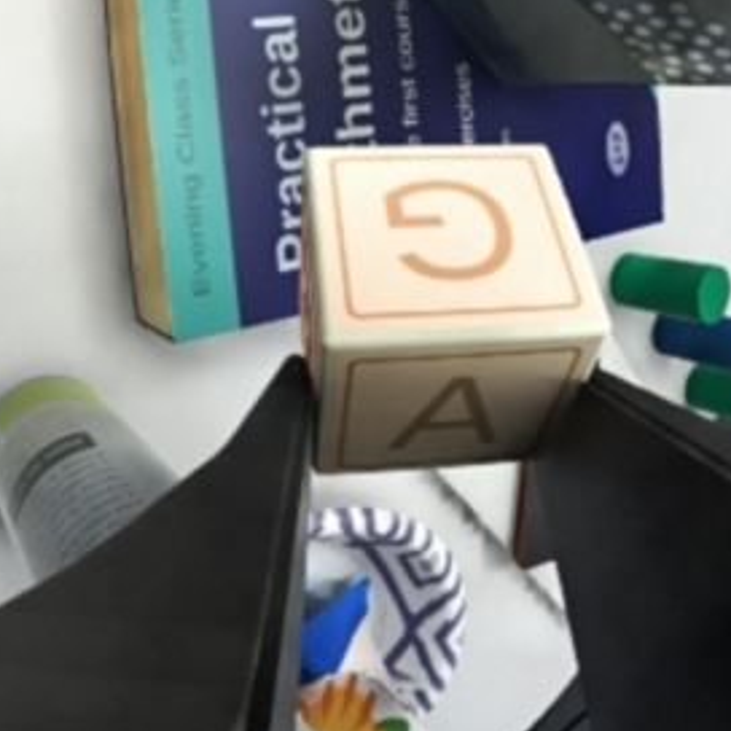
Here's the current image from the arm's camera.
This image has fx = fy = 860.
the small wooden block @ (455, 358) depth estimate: 8.4 centimeters
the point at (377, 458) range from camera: 10.0 centimeters
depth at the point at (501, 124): 31.7 centimeters
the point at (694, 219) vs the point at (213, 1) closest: The point at (213, 1)
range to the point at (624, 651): 8.1 centimeters
